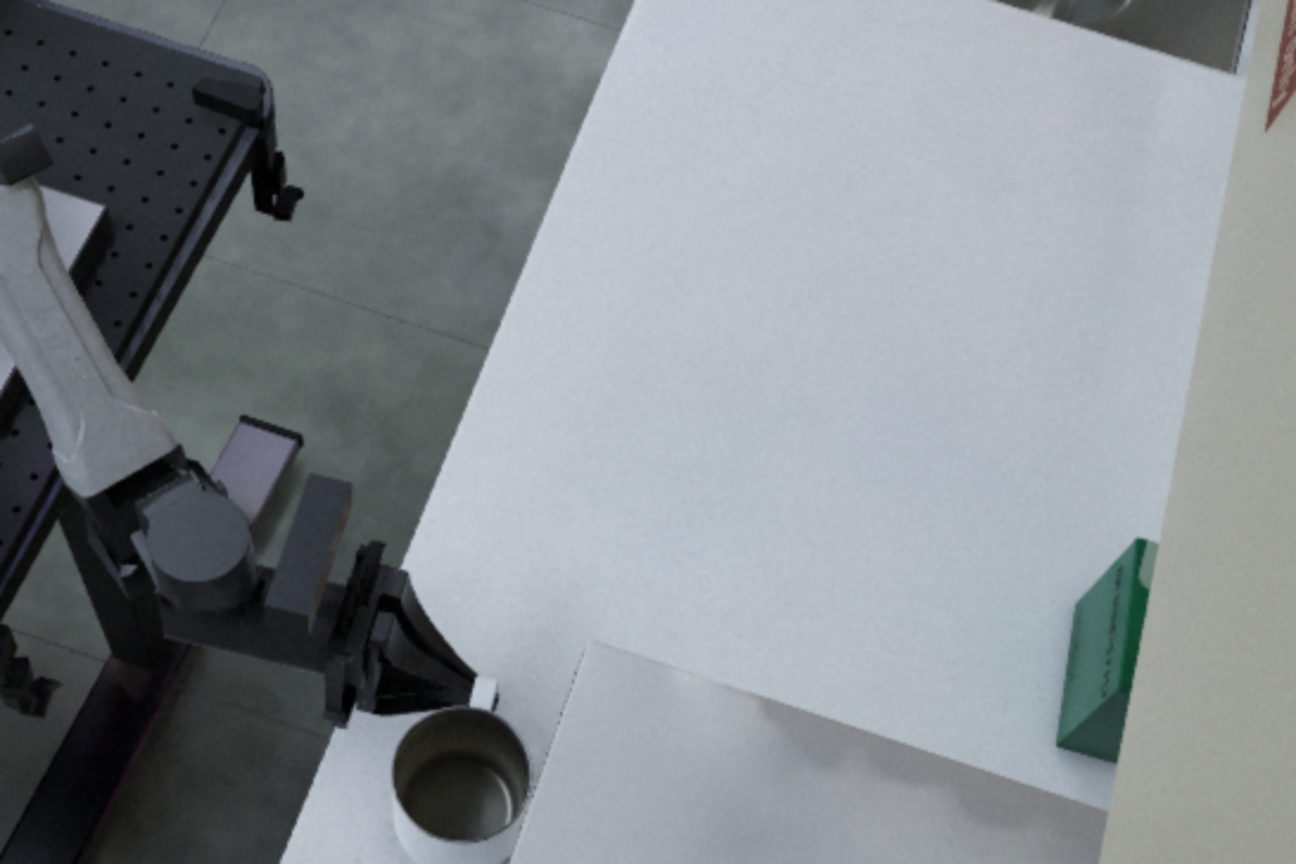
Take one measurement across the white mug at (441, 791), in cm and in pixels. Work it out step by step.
Physical span ≈ 8.6 cm
Opposite edges: (394, 812), (529, 754)
Span in pixels = √((529 − 394)² + (812 − 754)²) = 147 px
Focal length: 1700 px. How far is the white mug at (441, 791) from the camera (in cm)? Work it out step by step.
Depth = focal length × physical span ÷ span in pixels = 1700 × 8.6 ÷ 147 = 99.5 cm
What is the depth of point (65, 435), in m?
1.00
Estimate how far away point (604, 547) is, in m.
1.23
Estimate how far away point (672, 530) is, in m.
1.25
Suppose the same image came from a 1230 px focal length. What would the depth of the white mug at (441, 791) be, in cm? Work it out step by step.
Depth = focal length × physical span ÷ span in pixels = 1230 × 8.6 ÷ 147 = 72.0 cm
